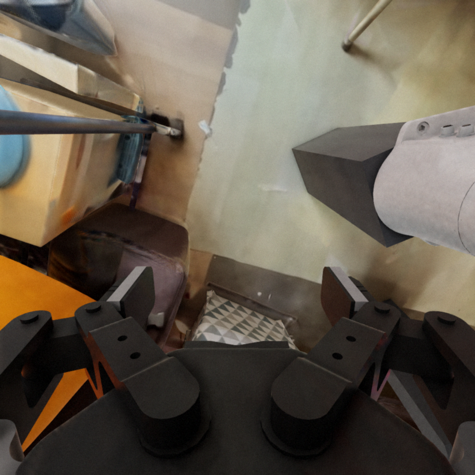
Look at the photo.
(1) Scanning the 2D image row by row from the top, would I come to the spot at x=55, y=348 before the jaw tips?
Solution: No.
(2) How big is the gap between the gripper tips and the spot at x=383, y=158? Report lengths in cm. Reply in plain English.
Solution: The distance separating the spot at x=383, y=158 from the fingertips is 34.5 centimeters.
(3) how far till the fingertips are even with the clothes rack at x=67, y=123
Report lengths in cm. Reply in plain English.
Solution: Depth-wise, along the approach, the clothes rack at x=67, y=123 lies in front of the fingers by 21.6 centimeters.
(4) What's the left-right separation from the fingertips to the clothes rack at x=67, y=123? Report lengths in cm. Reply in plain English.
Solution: The lateral offset of the clothes rack at x=67, y=123 from the gripper fingertips is 19.6 centimeters left.
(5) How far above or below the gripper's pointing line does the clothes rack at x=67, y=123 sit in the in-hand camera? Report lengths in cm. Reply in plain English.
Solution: In the wrist view, the vertical jog that puts the tool tip in line with the clothes rack at x=67, y=123 is 9.2 centimeters up.
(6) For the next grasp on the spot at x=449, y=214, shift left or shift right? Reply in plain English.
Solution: Measured against the claw, the spot at x=449, y=214 lies right.
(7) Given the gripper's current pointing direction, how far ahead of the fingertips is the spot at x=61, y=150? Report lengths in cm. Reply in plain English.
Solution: To be level with the spot at x=61, y=150, the gripper must still advance 29.8 centimeters.
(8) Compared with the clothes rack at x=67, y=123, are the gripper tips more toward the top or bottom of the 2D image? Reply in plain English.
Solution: The gripper tips are closer to the bottom edge than the clothes rack at x=67, y=123.
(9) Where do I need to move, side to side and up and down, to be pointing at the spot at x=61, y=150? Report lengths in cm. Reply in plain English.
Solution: The planar move that aligns the end effector with the spot at x=61, y=150 is 25.6 centimeters left and 6.1 centimeters up.
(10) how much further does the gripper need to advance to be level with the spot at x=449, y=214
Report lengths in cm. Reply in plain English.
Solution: The approach-axis offset between the TCP and the spot at x=449, y=214 is 14.8 centimeters.
